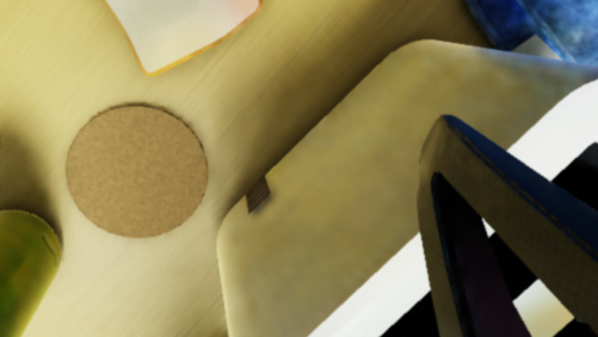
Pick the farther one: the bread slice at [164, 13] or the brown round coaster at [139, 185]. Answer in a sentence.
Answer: The brown round coaster sits farther back.
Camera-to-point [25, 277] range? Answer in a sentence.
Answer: The camera is 27.2 cm from point [25, 277].
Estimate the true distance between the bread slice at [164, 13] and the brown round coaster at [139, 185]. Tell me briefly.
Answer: About 12.5 cm.
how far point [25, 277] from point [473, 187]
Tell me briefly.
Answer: About 27.5 cm, straight-line.
